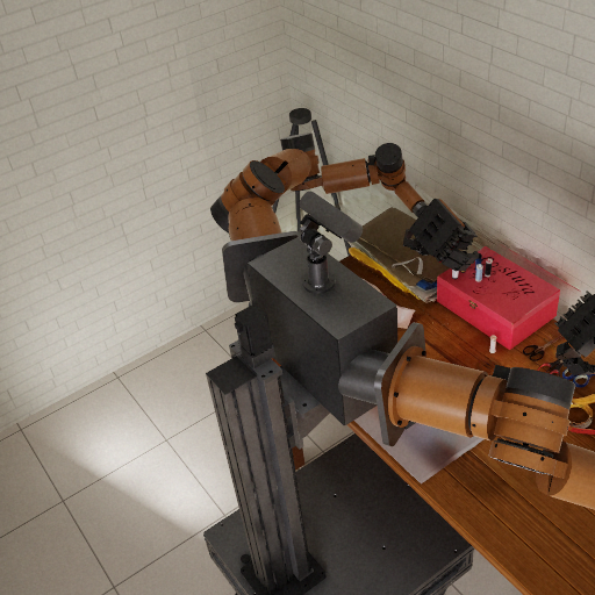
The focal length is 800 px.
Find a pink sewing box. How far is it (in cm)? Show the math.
Location: (520, 293)
Opposite edges: (476, 327), (517, 265)
Span in the image = sqrt((517 - 476)^2 + (327 - 265)^2) = 74 px
Actual span: about 24.0 cm
Depth = focal length * actual span / span in the image = 800 * 24.0 / 74 = 259.5 cm
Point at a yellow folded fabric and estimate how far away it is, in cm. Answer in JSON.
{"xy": [374, 265], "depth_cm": 266.9}
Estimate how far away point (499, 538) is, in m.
1.901
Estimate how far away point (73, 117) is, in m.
2.820
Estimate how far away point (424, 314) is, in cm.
250.7
